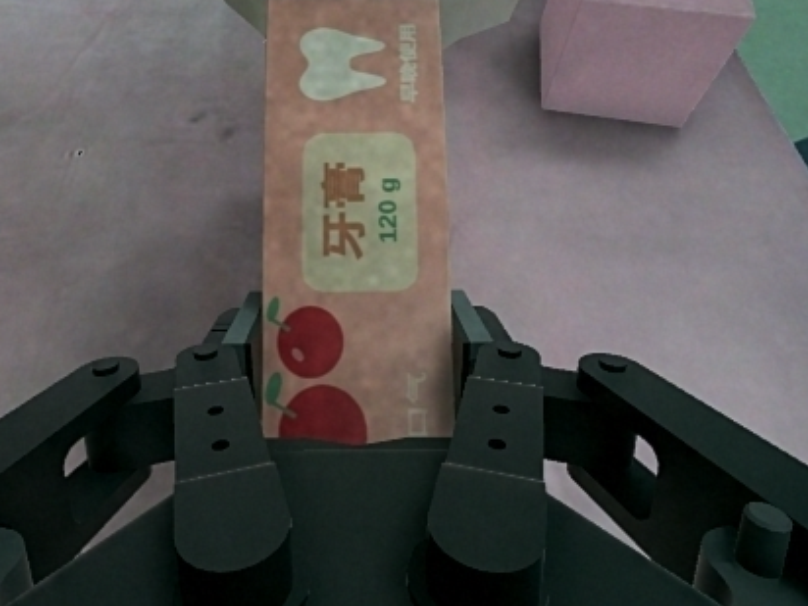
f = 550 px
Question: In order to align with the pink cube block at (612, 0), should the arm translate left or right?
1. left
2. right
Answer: 2.

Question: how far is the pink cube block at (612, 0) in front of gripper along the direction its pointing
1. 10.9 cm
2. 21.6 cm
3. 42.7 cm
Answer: 1.

